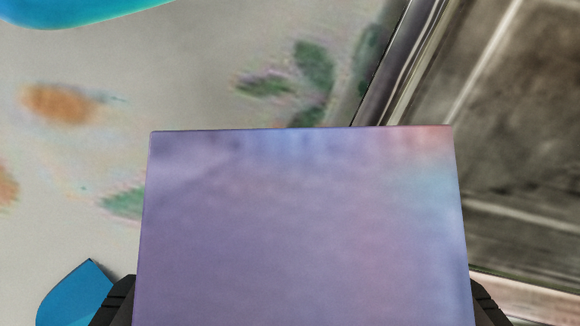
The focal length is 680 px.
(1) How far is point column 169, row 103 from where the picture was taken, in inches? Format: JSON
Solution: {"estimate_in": 9.7}
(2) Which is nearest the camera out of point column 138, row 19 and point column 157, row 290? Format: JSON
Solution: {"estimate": "point column 157, row 290"}
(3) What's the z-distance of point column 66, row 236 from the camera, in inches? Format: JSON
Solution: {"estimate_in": 11.4}
